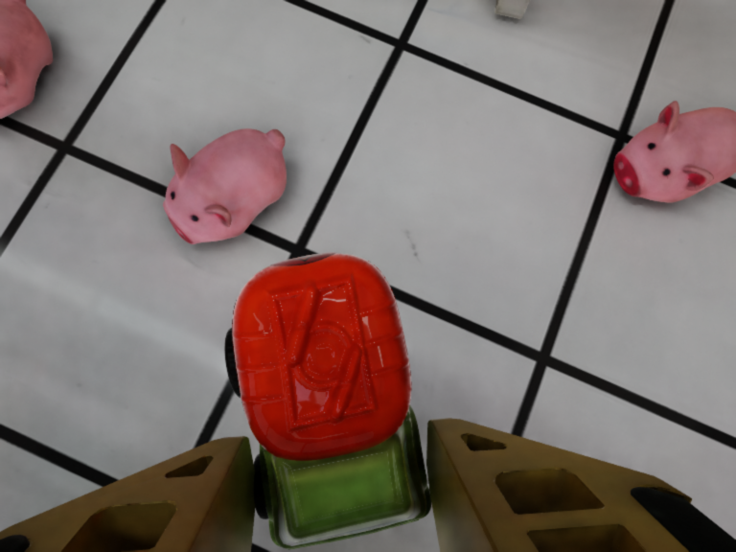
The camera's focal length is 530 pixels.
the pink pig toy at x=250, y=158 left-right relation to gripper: left
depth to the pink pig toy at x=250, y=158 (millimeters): 182
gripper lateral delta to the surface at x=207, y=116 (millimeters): 49 left
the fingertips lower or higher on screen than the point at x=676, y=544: higher
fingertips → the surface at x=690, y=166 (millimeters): 167
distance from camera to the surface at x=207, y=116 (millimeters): 213
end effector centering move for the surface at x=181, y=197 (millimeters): 51 left, 10 up
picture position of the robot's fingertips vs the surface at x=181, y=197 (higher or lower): lower
